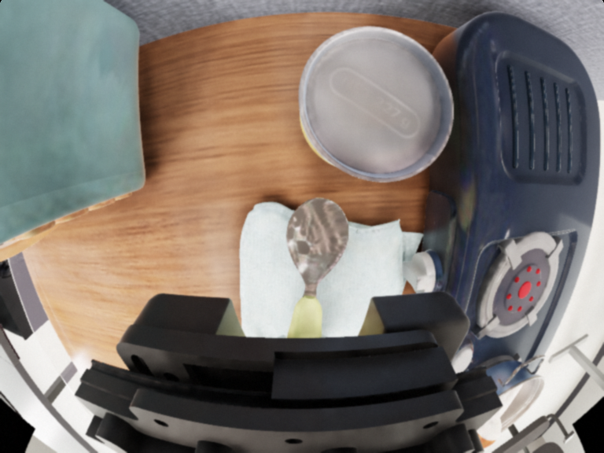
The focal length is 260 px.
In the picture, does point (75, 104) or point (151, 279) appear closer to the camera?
point (75, 104)

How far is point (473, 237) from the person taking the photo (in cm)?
11.6

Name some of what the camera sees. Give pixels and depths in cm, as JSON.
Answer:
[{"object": "green handled spoon", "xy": [322, 241], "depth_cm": 13.1}]

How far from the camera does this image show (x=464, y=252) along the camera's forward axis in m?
0.120

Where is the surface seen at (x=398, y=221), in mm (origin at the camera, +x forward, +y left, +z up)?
(151, -59, 3)

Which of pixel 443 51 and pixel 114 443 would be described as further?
pixel 443 51

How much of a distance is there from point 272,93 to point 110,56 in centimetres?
9.4

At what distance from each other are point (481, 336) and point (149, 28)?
0.302 metres

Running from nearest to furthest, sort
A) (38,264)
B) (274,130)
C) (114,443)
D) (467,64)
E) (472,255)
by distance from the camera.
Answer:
(114,443) < (467,64) < (472,255) < (274,130) < (38,264)

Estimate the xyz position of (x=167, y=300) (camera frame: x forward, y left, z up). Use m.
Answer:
(0.049, 0.029, -0.016)

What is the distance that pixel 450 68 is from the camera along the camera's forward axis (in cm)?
10.3

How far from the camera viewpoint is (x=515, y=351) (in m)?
0.152

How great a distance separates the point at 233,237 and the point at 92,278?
149mm

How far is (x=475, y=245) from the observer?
0.384ft

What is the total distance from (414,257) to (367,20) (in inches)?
6.03

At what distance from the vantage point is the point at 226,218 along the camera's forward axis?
15.9 centimetres

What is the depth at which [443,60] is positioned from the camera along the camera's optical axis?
0.359ft

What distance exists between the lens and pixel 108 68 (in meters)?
0.082
